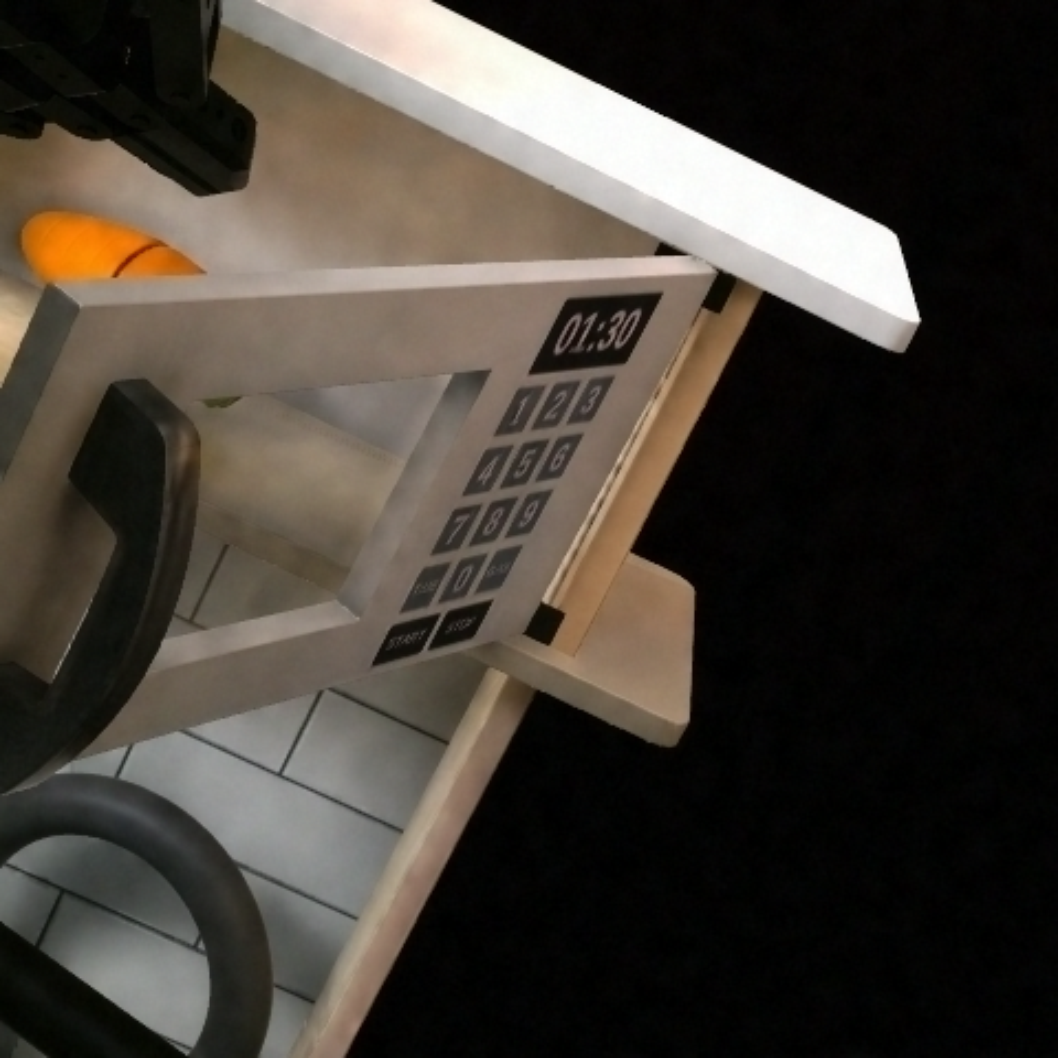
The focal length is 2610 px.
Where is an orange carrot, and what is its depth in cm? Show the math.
Pixel: (47, 234)
Opposite edges: (24, 251), (150, 235)
Span in the image = sqrt((150 - 24)^2 + (251 - 235)^2) = 127 px
Actual span ≈ 4.2 cm
Depth = focal length * actual span / span in the image = 2610 * 4.2 / 127 = 86.3 cm
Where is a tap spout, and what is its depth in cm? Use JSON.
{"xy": [245, 968], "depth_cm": 83.0}
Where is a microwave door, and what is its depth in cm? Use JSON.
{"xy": [148, 497], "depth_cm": 50.6}
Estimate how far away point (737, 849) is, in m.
1.69
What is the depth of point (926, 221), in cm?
157.0
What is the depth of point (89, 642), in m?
0.52
